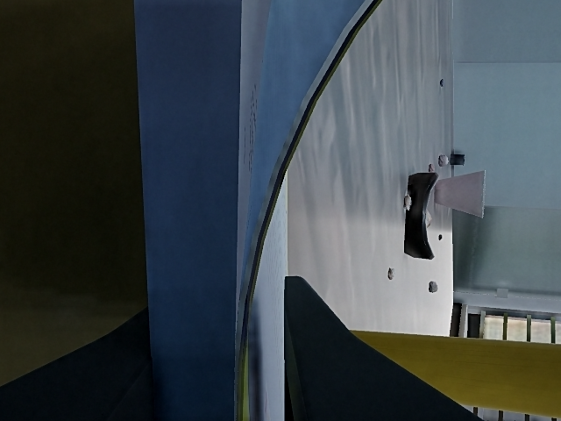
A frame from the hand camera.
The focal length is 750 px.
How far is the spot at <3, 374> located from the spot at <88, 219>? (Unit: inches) Estimated: 2.2 in.
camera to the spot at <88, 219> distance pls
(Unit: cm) 23.9 cm or so.
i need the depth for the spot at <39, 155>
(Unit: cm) Roughly 21.2 cm from the viewpoint.
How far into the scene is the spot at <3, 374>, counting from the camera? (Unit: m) It's about 0.201 m away.
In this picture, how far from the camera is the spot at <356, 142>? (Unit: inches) The depth is 79.7 in.
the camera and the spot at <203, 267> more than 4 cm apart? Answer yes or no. Yes
